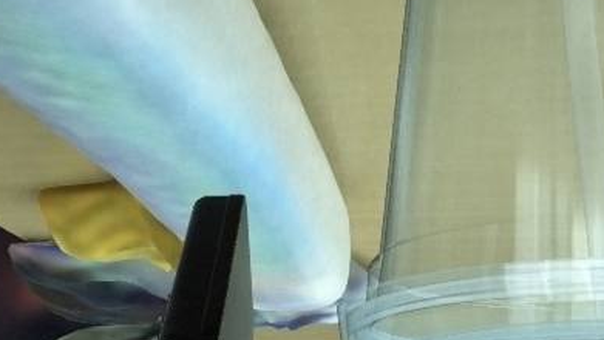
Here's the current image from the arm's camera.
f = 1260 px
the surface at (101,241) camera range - 594 millimetres
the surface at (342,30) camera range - 401 millimetres
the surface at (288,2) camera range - 381 millimetres
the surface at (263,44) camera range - 370 millimetres
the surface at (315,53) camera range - 421 millimetres
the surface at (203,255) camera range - 140 millimetres
